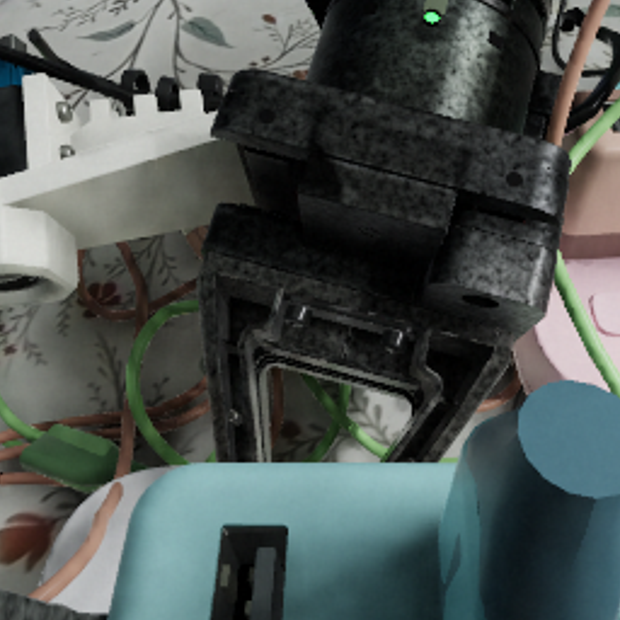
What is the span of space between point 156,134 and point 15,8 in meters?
0.258

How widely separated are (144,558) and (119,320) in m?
0.193

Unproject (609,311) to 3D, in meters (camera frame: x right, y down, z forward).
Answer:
(0.086, 0.000, 0.204)

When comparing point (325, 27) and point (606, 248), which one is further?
point (606, 248)

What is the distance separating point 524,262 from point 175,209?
9.6cm

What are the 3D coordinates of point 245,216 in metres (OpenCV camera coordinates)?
(-0.013, -0.020, 0.150)

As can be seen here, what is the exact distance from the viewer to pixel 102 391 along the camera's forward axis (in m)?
0.233

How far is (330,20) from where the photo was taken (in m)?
0.172

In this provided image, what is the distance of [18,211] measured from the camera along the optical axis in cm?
16.4

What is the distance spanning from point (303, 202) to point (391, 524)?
3.07 inches

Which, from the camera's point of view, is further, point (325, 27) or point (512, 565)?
point (325, 27)

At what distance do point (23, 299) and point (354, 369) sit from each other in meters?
0.091

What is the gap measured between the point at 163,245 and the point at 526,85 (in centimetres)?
14.8

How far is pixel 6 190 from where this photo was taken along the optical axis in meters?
0.162

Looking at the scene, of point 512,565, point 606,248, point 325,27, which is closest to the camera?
point 512,565

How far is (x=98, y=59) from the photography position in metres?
0.333

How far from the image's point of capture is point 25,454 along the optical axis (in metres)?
0.209

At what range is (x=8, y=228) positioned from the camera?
161 millimetres

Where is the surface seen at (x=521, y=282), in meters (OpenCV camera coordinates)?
(0.037, -0.005, 0.123)

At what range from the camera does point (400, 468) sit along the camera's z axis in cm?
6.2

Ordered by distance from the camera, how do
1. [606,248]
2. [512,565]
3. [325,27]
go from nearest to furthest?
[512,565] → [325,27] → [606,248]

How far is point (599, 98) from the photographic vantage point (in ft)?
0.560
